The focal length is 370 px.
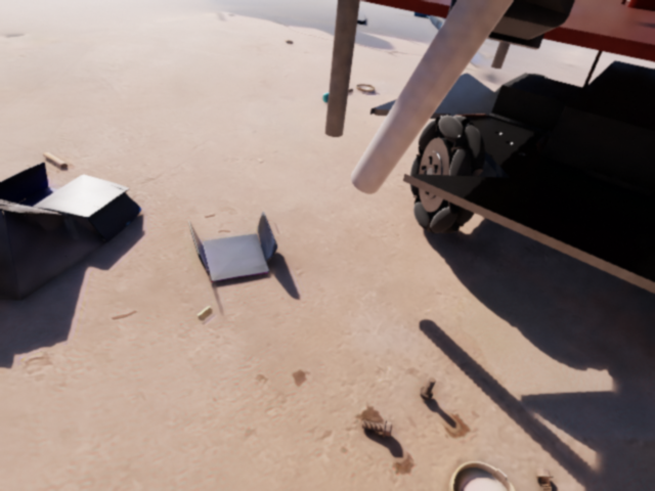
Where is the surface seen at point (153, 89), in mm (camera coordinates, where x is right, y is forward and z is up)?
(-371, 782, 331)

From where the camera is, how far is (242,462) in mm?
262

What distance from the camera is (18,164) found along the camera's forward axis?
51.4 cm

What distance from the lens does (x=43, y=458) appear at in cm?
24.9

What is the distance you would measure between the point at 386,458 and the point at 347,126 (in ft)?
2.028

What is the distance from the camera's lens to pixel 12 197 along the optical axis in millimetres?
438

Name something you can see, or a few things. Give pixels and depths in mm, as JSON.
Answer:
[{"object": "small grey bracket", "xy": [252, 260], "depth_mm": 415}]

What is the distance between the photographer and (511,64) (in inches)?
54.38

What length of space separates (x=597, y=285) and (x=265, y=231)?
0.409 metres

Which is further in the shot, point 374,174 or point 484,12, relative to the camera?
point 374,174

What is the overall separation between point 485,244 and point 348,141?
32.7 centimetres

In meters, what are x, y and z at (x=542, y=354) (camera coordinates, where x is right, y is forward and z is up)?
(0.213, 0.364, -0.108)

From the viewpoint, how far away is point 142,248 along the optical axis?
1.362ft

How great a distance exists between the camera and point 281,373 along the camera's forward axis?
31.8cm

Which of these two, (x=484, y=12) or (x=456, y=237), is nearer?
(x=484, y=12)

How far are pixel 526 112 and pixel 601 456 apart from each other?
390 millimetres

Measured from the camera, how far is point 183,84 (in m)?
0.823
